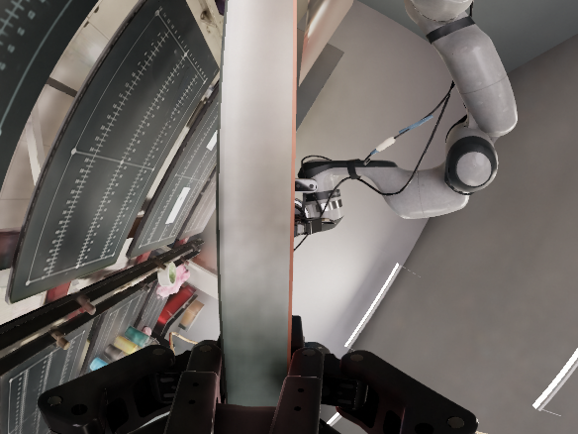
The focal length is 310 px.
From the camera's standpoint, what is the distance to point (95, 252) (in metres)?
0.611

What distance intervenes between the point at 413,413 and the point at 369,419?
3.3 cm

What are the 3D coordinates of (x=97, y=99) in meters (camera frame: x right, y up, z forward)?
(-0.286, 0.174, 0.375)

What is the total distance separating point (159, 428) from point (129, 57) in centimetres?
48.8

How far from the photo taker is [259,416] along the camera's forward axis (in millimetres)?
78

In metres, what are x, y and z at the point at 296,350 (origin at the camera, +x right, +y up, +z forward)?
(0.003, -0.054, 0.116)

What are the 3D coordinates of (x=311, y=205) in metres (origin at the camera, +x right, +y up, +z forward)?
(0.056, 0.028, 0.767)

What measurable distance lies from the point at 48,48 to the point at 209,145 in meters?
0.773

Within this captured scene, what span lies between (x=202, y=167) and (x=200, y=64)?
503mm

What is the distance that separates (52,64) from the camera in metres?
0.256

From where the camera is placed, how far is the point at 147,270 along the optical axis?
98.8cm

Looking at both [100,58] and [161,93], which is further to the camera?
[161,93]

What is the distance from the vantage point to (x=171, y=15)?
0.411 metres

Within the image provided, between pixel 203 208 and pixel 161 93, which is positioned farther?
pixel 203 208

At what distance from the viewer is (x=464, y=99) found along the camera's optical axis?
0.498 m

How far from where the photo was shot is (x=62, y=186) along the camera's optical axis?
398 mm

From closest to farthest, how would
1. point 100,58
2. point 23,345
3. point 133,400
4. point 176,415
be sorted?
point 176,415 < point 133,400 < point 100,58 < point 23,345

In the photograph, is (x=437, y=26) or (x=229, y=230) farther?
(x=437, y=26)

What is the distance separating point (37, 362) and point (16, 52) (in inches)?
26.75

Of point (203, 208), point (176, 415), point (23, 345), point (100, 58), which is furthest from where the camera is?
point (203, 208)

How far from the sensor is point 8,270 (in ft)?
3.894

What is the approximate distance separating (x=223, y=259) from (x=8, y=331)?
577 millimetres

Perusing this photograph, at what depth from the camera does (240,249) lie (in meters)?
0.101
